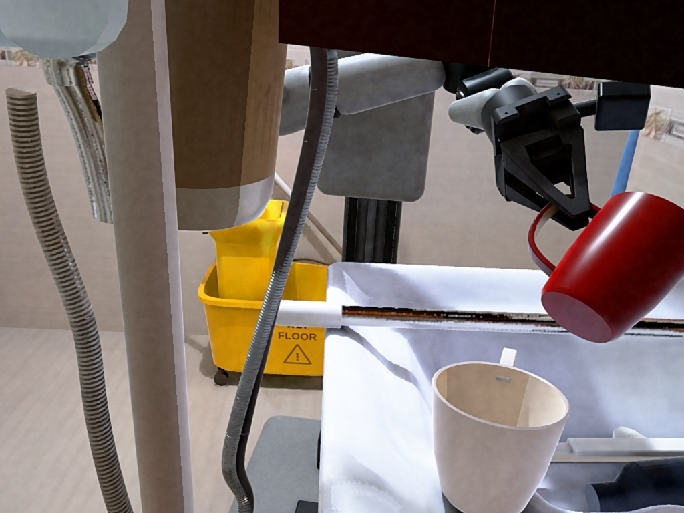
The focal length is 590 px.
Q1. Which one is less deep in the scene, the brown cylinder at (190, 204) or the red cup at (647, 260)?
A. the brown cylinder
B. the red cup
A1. A

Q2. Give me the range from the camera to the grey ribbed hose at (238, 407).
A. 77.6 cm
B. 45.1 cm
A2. B

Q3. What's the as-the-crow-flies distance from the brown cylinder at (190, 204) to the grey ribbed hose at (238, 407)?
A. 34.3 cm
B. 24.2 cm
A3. B

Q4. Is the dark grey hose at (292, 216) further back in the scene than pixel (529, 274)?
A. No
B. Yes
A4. A

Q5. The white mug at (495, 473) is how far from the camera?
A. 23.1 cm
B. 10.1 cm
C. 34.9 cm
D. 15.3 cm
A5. C

